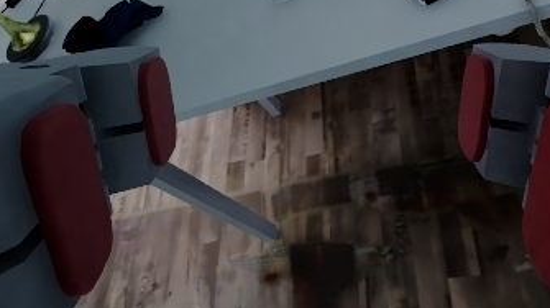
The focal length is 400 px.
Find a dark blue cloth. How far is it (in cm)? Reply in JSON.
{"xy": [89, 31], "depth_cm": 71.7}
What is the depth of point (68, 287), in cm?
6.3
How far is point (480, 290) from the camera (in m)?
1.035
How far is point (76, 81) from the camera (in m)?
0.087
